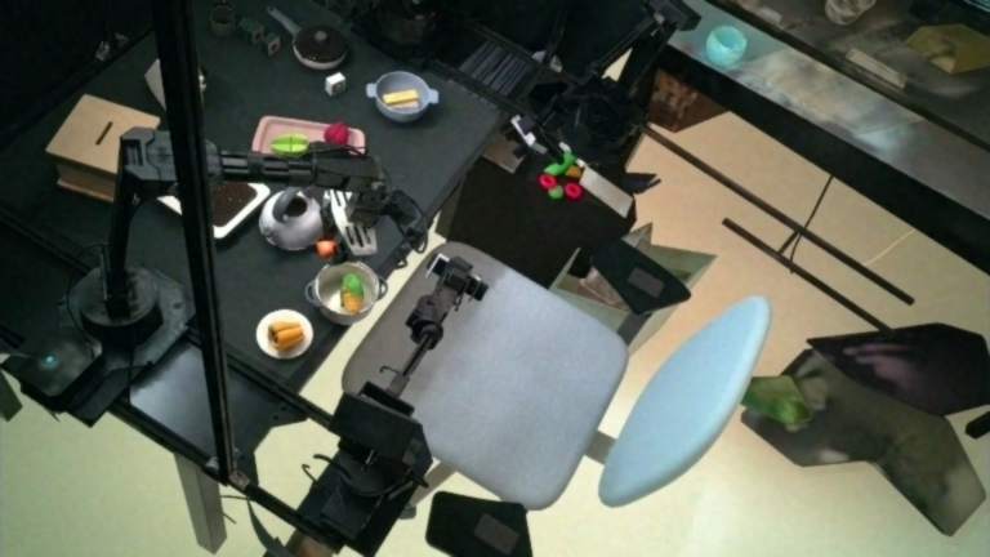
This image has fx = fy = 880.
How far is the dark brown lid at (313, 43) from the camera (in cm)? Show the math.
Actual size ≈ 11.4 cm
Edges: (293, 43), (346, 43)
Size in pixels = 346 - 293 = 53 px
Distance = focal length * actual size / size in pixels = 880 * 11.4 / 53 = 189.3 cm
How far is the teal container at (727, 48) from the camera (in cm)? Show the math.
Actual size ≈ 10.7 cm
Edges: (716, 63), (734, 27)
Size in pixels = sqrt((734 - 716)^2 + (63 - 27)^2) = 40 px
Distance = focal length * actual size / size in pixels = 880 * 10.7 / 40 = 235.4 cm
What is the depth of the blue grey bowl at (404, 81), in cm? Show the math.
Actual size ≈ 12.5 cm
Edges: (386, 73), (420, 116)
Size in pixels = sqrt((420 - 386)^2 + (116 - 73)^2) = 55 px
Distance = focal length * actual size / size in pixels = 880 * 12.5 / 55 = 200.0 cm
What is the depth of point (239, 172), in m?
1.257
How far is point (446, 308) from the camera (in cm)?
132.1
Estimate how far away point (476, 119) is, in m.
1.970
